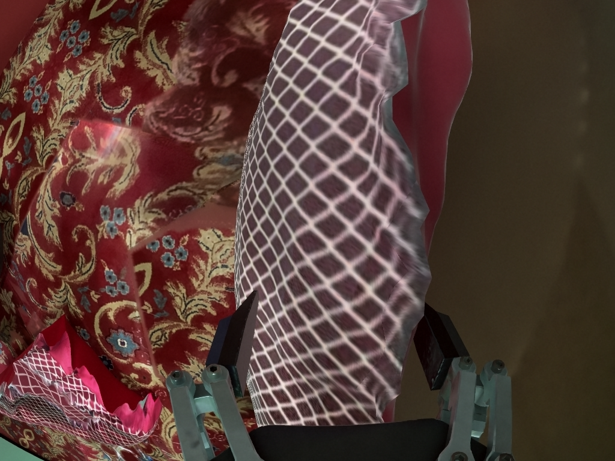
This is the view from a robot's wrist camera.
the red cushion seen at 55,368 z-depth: 440 millimeters
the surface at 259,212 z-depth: 187 millimeters
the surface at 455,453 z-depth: 63 millimeters
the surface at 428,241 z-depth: 138 millimeters
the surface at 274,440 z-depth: 77 millimeters
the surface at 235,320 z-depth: 130 millimeters
